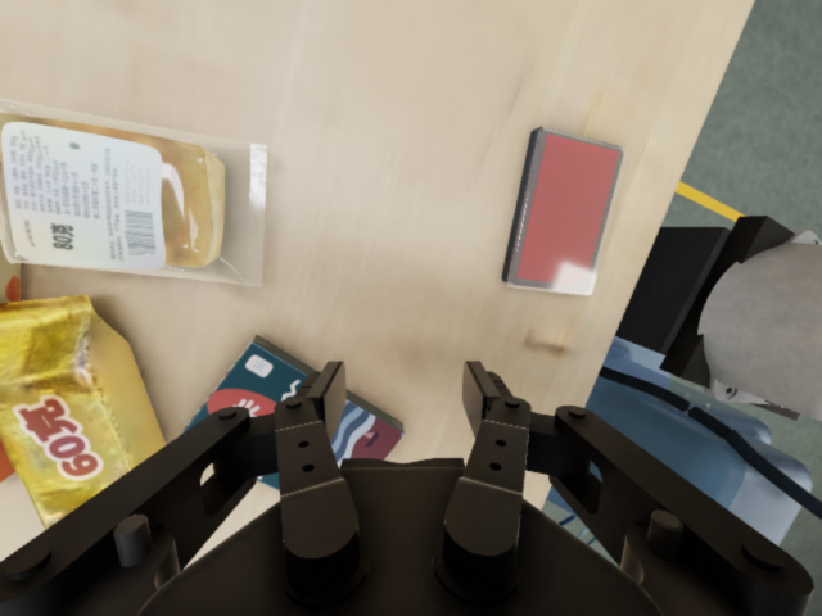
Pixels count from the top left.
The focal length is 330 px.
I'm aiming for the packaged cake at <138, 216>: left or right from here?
left
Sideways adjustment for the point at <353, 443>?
My estimate is 1.7 inches to the left.
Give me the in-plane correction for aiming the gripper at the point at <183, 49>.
Correction is 5.4 inches to the left and 7.0 inches up.
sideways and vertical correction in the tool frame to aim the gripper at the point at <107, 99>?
The in-plane displacement from the gripper axis to the point at <107, 99> amounts to 7.2 inches to the left and 5.8 inches up.
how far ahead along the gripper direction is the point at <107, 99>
I'd say 3.5 inches.
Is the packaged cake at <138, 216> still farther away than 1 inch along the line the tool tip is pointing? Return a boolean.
true
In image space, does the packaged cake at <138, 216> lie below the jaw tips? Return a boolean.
False.
